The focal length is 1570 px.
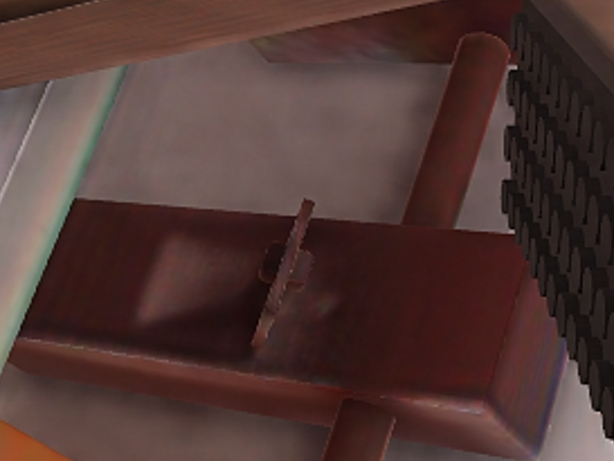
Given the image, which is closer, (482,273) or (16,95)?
(16,95)

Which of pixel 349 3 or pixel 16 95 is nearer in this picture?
pixel 349 3

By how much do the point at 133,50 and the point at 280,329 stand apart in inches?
12.31

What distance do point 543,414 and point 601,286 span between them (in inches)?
17.41

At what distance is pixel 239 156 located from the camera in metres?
0.672

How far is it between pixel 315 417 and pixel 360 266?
63 mm

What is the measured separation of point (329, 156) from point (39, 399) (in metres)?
0.161

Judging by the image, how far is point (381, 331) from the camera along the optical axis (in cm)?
53.2

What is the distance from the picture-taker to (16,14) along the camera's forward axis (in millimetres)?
185

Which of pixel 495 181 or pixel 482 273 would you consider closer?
pixel 482 273

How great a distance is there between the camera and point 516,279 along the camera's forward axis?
1.688 ft

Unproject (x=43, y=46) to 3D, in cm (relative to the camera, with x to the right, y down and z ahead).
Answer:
(-3.9, -2.7, 23.1)

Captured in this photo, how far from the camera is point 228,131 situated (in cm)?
68.2

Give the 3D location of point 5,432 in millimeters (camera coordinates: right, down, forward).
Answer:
(-52, 35, 272)

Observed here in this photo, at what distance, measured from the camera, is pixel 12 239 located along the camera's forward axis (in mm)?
269

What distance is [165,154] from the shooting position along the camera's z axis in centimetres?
69.5

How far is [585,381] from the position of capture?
101 millimetres
